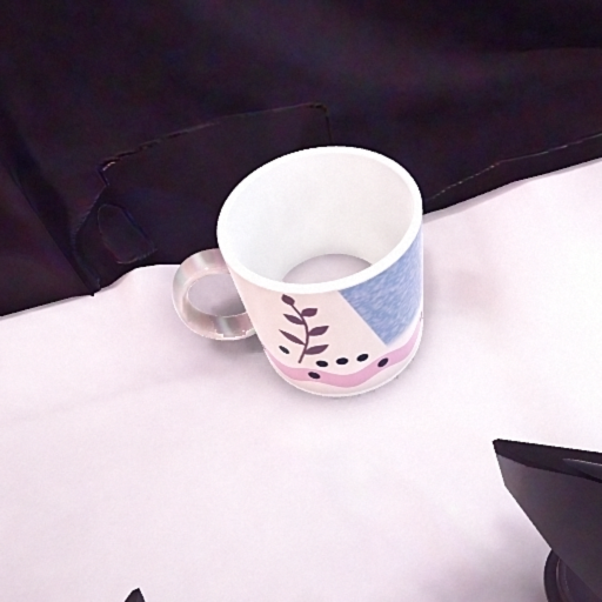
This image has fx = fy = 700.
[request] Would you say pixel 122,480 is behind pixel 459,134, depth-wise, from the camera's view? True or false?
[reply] false
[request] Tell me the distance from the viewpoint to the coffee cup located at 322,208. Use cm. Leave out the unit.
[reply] 33.1
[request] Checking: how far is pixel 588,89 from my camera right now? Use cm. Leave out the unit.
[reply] 36.6
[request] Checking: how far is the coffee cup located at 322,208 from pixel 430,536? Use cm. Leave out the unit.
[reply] 15.3
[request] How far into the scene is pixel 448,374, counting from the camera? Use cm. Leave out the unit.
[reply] 31.8
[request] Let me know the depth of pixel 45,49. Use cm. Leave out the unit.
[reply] 33.2
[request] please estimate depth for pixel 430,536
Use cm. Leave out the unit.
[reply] 26.9
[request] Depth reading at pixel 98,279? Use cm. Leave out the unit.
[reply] 36.5
